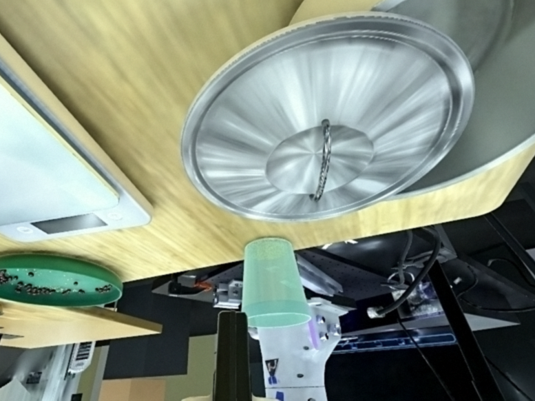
<question>Relative to the fingertips, is the silver lid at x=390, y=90 or the mint green cup at x=284, y=303 nearer?
1: the silver lid
2: the mint green cup</question>
<answer>1</answer>
